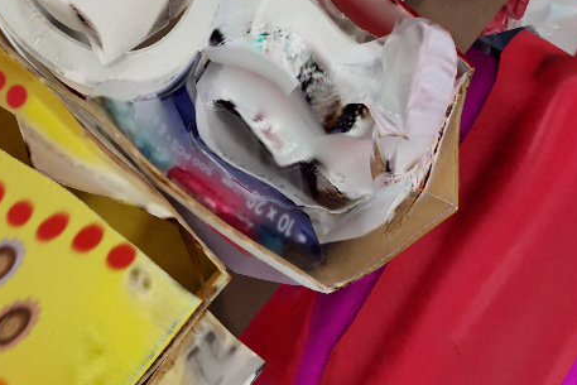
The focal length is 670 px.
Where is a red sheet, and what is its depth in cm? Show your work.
Position in the image: (417, 379)
Edge pixels: (386, 265), (565, 374)
Size in pixels = √((565 - 386)² + (374 - 265)²) = 210 px
Physical size ≈ 17.4 cm
Distance from the camera = focal length × physical size / size in pixels = 670 × 17.4 / 210 = 55.5 cm
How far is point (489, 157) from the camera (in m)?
0.57
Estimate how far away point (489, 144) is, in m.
0.57
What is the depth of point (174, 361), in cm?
31.2
